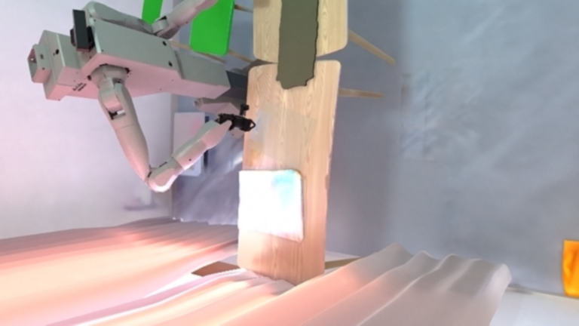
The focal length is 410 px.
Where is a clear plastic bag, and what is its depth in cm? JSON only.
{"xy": [272, 135], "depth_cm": 228.5}
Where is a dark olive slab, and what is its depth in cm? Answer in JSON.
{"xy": [298, 13], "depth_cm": 219.0}
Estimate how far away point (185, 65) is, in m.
2.251
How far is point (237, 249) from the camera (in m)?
2.447
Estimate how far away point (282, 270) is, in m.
2.269
